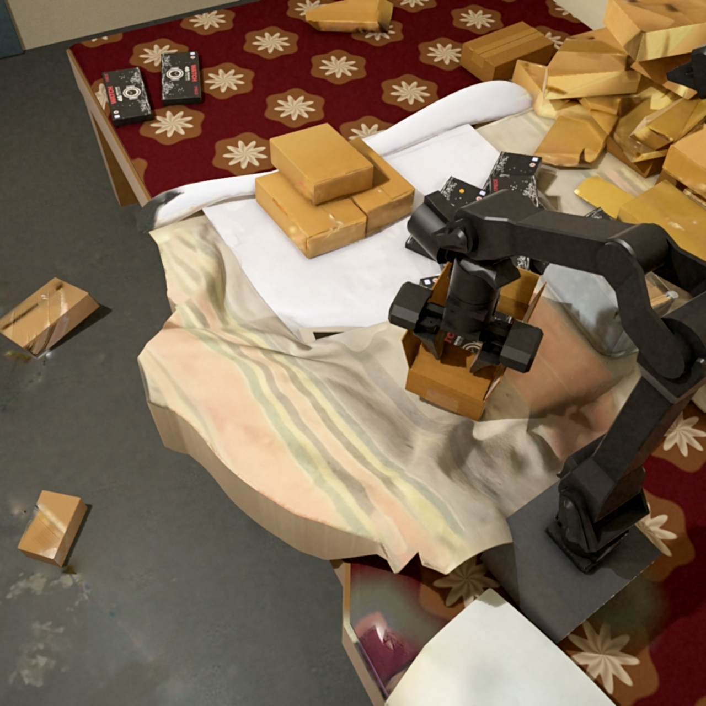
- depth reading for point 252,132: 1.46 m
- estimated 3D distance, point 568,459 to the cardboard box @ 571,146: 0.89 m
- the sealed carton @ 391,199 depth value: 1.25 m
